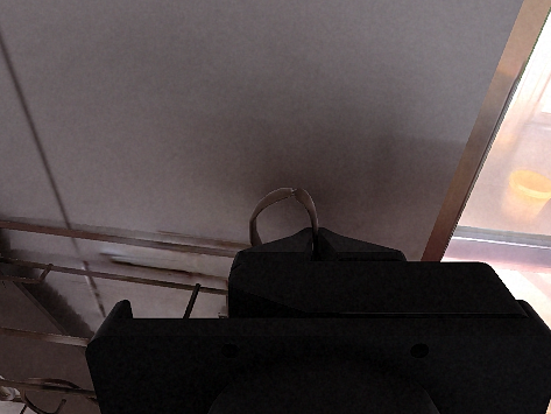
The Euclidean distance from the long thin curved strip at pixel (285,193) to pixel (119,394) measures 95mm.
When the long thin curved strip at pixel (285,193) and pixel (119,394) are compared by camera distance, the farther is the long thin curved strip at pixel (285,193).
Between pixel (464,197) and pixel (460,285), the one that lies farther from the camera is pixel (464,197).
